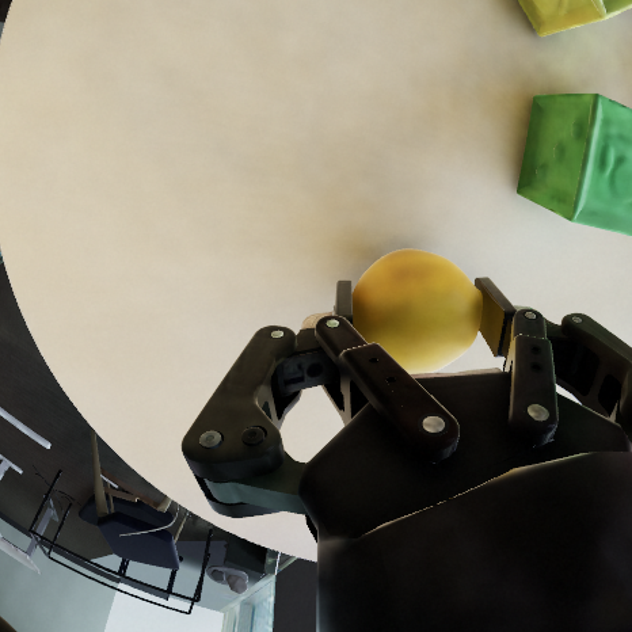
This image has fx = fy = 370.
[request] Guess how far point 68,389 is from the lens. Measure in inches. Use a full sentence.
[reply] The camera sees point 68,389 at a depth of 10.1 in.
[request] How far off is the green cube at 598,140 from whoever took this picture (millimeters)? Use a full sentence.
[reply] Relative to the camera, the green cube at 598,140 sits at a depth of 99 mm.
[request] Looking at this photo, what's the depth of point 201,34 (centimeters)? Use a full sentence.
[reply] In camera coordinates, point 201,34 has a depth of 13.1 cm.
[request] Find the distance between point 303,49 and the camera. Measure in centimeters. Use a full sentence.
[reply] Looking through the camera, point 303,49 is about 13.4 cm away.
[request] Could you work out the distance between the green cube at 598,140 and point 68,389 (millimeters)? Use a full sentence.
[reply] The distance from the green cube at 598,140 to point 68,389 is 379 mm.
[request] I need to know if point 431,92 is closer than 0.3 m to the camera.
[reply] Yes
